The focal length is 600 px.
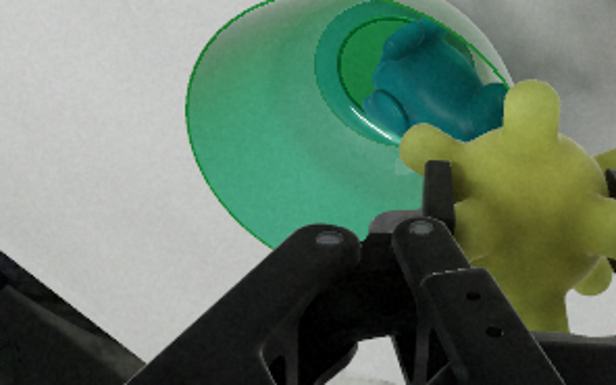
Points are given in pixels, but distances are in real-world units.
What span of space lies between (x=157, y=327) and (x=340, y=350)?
1.465 feet

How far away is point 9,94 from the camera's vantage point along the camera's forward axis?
42.6cm

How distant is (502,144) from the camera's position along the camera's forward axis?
0.149 m

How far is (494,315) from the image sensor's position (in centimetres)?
8.7

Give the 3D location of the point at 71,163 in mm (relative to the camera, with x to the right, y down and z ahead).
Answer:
(-155, -23, 449)

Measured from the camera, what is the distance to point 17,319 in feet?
6.351

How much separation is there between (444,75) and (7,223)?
0.394 m

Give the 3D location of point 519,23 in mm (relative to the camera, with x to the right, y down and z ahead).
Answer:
(104, -83, 273)

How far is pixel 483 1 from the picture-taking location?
27.2 cm

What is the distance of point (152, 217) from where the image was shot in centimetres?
45.8

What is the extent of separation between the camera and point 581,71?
276 millimetres

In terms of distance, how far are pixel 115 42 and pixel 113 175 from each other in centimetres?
10.8

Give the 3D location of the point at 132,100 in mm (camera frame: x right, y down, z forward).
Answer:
(-104, -59, 394)

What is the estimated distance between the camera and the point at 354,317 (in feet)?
0.396

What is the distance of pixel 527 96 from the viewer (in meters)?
0.139
